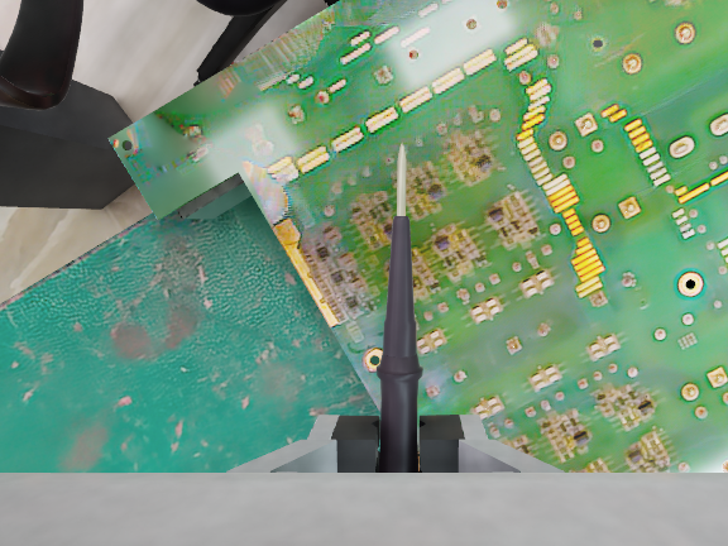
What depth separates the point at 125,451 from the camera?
22.5 cm

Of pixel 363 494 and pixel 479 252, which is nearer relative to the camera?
pixel 363 494

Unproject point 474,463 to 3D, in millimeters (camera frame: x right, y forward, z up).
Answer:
(22, 106, -38)

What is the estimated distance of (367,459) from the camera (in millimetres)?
113

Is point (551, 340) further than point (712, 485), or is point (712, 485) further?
point (551, 340)

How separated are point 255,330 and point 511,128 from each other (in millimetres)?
123

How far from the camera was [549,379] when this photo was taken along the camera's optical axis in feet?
0.555

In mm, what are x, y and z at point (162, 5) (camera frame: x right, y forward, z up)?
(-341, 944, 456)

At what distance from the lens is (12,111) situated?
0.637m

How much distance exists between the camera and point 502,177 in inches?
6.45

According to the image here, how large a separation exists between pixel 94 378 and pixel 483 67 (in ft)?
0.618

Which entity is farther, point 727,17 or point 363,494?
point 727,17

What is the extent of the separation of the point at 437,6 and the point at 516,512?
0.479ft

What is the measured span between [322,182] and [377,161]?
0.018 metres

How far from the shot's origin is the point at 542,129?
161mm

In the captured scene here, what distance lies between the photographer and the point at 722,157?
0.157m

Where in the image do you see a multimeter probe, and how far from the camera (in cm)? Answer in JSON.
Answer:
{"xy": [407, 370], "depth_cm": 11.7}

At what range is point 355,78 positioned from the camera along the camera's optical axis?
0.541ft
